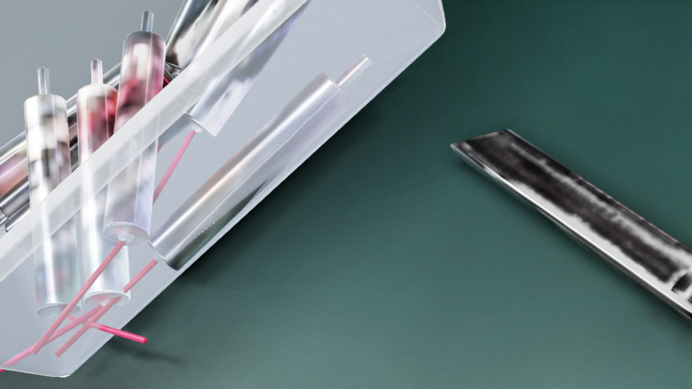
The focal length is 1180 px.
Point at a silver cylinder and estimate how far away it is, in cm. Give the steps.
Pixel: (48, 112)
Edge pixels: (26, 139), (68, 136)
Size in pixels = √((68 − 26)² + (139 − 136)²) = 42 px
Actual size ≈ 1.1 cm
Depth = focal length × actual size ÷ size in pixels = 1180 × 1.1 ÷ 42 = 30.9 cm
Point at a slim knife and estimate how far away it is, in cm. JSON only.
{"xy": [649, 247], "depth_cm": 22.2}
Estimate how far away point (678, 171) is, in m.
0.237
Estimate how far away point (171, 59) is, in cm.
32.5
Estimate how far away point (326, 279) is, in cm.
27.0
